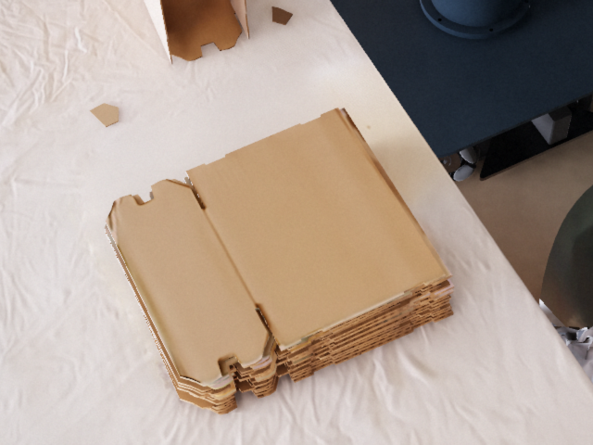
Tell me the distance from the camera to the cardboard scrap at pixel (106, 114). In m, please. Just the number.
1.51

What's the length of the vector from the cardboard scrap at pixel (106, 114) to the flat cartons at pixel (337, 217), in m? Just the number.
0.34

which is deeper the point at (471, 76) or the flat cartons at pixel (337, 217)
point at (471, 76)

For this image, determine the depth of the point at (500, 127). In m, please. Just the number.
2.03

Between the point at (391, 25) and the point at (136, 290), what's closest to the camera?
point at (136, 290)

Estimate how far from the lens the point at (280, 340) is. In m, please. Just the number.
1.26

For this image, determine the depth of the point at (470, 128). In m, please. Just the number.
2.03

